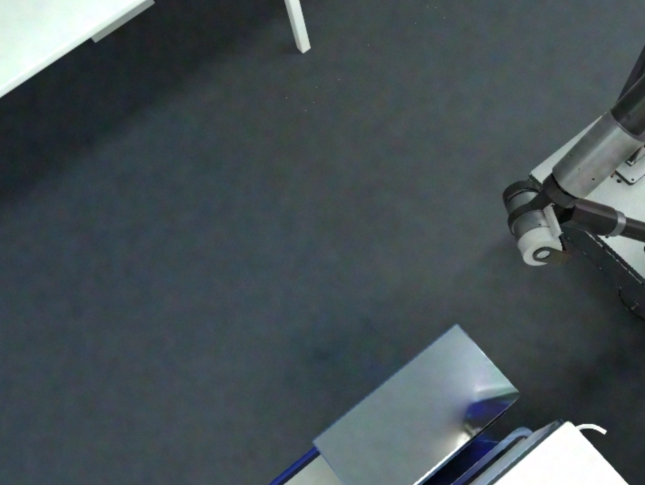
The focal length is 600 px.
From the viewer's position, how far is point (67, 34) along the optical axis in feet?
5.153

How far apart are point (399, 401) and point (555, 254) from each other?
0.555 m

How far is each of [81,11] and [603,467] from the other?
160.0 cm

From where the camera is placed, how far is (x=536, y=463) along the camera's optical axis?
109.8cm

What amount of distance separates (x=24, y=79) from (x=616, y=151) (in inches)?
54.78

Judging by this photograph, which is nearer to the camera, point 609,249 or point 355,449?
point 355,449

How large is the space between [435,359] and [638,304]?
666 millimetres

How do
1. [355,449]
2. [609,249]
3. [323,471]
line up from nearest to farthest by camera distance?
[355,449], [323,471], [609,249]

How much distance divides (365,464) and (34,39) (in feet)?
4.323

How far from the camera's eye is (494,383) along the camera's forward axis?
129.1 centimetres

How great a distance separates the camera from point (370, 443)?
4.203ft

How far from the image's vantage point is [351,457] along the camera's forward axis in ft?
4.186

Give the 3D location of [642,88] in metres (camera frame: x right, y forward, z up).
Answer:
(0.413, 0.769, 0.196)

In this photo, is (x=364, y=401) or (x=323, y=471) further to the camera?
(x=323, y=471)

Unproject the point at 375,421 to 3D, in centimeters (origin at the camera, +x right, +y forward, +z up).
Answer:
(11.8, 129.7, -39.4)

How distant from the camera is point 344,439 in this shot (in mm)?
1293

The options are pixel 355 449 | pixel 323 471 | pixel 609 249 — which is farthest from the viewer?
pixel 609 249

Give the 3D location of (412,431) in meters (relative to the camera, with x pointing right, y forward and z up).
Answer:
(0.198, 1.277, -0.411)

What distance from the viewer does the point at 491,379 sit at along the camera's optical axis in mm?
1295

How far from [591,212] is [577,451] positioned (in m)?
0.455

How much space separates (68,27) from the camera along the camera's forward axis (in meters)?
1.579

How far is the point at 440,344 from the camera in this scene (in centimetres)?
134.2

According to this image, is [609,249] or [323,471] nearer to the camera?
[323,471]
